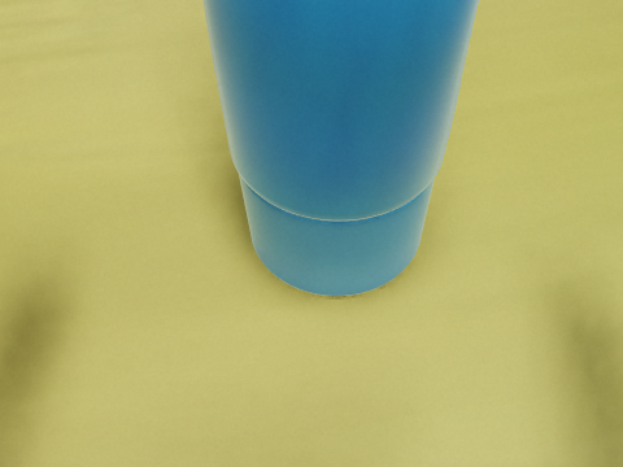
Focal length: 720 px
1. What's the depth of point (401, 149) in this frame? [inches]
3.6 inches
2. Estimate, in the real 3D scene, the distance from point (262, 78) to point (397, 144). [inches]
0.7 inches
3. how far apart point (399, 191) and point (401, 149)
[inches]
0.4 inches
4. Does point (379, 201) lie beyond 7 inches of the camera?
no
5. If I drew a straight line from point (369, 44) to point (318, 121), how long would it be? [inches]
0.5 inches
6. How far is point (399, 191) from me, looking through this camera? [inches]
4.0 inches
7. Estimate depth: point (369, 44). [inches]
3.1 inches
8. What's the range from the camera to point (318, 121)? [inches]
3.5 inches
